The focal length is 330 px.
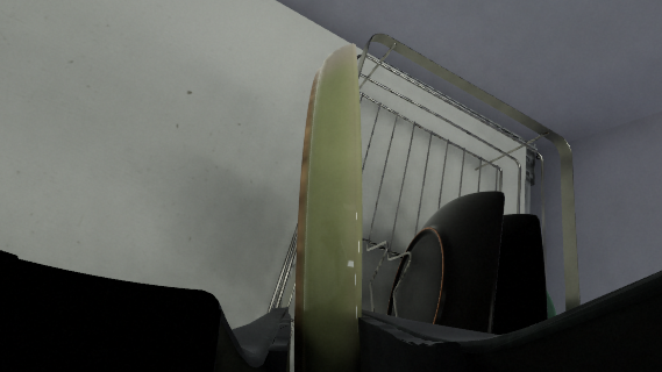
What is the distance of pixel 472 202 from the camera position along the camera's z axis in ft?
0.95

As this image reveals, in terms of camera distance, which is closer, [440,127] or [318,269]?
[318,269]

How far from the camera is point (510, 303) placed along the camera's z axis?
0.26 metres

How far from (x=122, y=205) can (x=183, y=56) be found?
0.650 ft

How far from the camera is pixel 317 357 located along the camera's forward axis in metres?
0.07

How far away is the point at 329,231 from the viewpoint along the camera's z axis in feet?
0.25

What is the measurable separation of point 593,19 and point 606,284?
13.21 inches

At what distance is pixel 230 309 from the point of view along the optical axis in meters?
0.34

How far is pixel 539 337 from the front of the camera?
0.03m

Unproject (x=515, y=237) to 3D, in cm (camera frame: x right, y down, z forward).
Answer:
(14.0, 3.8, 28.2)

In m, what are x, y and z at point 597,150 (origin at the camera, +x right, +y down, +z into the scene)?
(0.411, -0.060, 0.578)

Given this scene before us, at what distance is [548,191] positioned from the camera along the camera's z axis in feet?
2.04

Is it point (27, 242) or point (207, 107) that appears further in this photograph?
point (207, 107)

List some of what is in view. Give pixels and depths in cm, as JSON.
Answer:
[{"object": "beige green plate", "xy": [317, 340], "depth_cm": 7.5}, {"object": "wire dish rack", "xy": [571, 242], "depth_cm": 42.6}]

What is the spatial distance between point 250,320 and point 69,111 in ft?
0.97

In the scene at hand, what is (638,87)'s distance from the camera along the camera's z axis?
1.623ft

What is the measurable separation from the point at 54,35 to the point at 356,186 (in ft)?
1.42

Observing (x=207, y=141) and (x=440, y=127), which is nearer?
(x=207, y=141)
